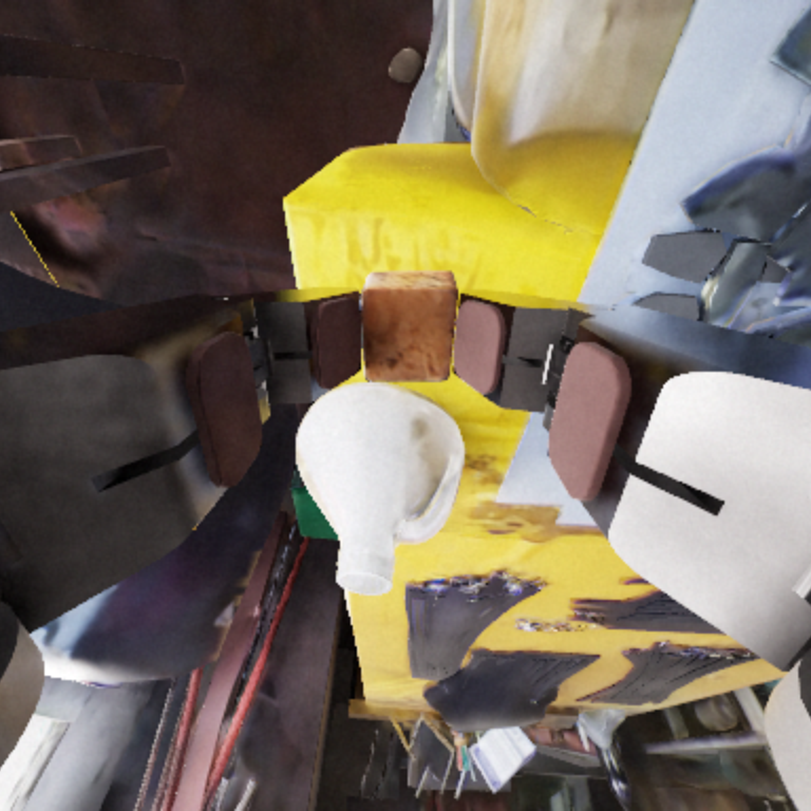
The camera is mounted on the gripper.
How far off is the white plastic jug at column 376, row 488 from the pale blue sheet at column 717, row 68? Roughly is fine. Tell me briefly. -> Somewhere around 30 cm.
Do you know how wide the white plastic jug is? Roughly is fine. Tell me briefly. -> Around 14 cm, I'd say.
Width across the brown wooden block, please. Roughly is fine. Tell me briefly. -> Around 4 cm, I'd say.
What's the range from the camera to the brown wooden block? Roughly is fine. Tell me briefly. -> Somewhere near 14 cm.
